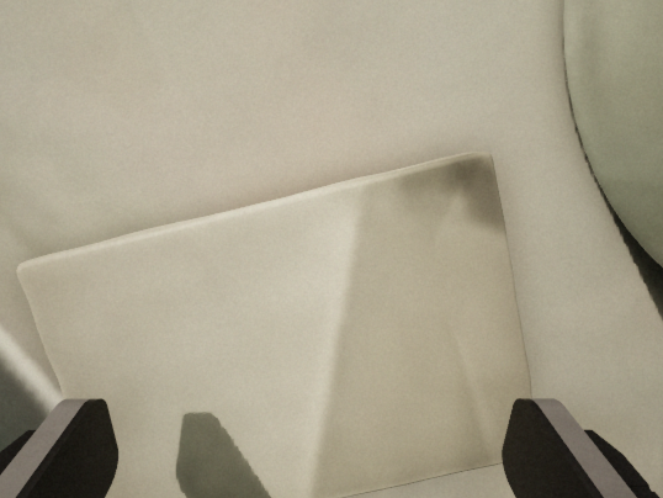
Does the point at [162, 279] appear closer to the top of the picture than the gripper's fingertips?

Yes

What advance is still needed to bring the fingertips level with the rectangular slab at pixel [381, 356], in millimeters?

17

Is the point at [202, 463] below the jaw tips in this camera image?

Yes

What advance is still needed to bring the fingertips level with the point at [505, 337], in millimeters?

18

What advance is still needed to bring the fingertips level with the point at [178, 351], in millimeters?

16

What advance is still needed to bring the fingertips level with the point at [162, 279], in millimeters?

20

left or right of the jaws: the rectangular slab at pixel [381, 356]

right

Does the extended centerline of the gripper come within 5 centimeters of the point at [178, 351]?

Yes

